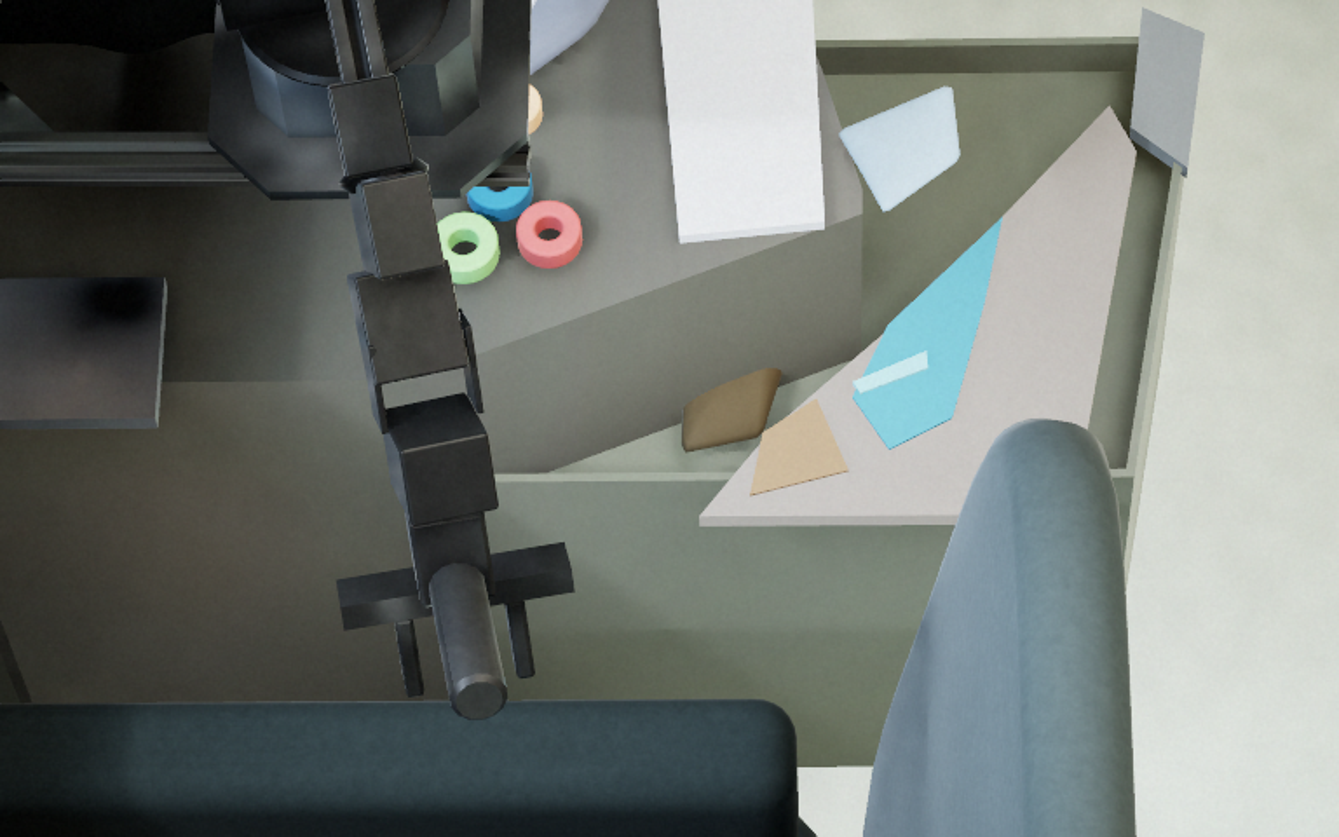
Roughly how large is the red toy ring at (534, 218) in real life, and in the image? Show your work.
True size ~ 3.7 cm
Edge pixels: (549, 200), (549, 268)
Apparent size = 268 - 200 = 68 px
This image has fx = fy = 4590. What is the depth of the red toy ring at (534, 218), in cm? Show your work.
Distance = focal length * true size / apparent size = 4590 * 3.7 / 68 = 249.8 cm
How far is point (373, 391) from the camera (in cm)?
190.5
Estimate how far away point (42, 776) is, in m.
2.217
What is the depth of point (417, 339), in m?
1.898
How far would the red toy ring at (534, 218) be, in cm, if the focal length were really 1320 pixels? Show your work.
Distance = focal length * true size / apparent size = 1320 * 3.7 / 68 = 71.8 cm
